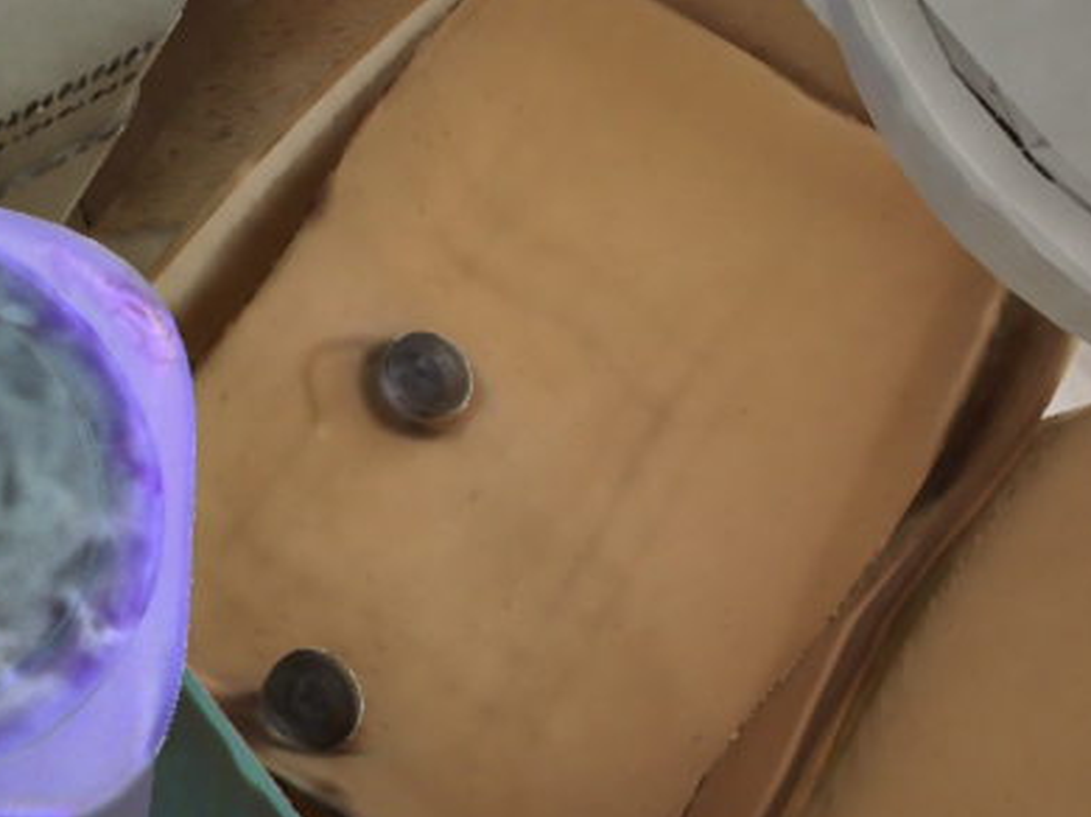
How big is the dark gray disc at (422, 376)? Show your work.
Real span ≈ 4.4 cm
Edge pixels: (391, 345), (457, 411)
Span in pixels = √((457 − 391)² + (411 − 345)²) = 93 px
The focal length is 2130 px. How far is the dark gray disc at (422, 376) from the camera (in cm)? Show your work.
Distance from the camera = focal length × real span / span in pixels = 2130 × 4.4 / 93 = 100.8 cm
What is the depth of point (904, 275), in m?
1.09
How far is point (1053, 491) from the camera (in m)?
0.98
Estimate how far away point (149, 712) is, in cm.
44.5
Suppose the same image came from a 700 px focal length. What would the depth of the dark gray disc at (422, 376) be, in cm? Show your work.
Distance from the camera = focal length × real span / span in pixels = 700 × 4.4 / 93 = 33.1 cm
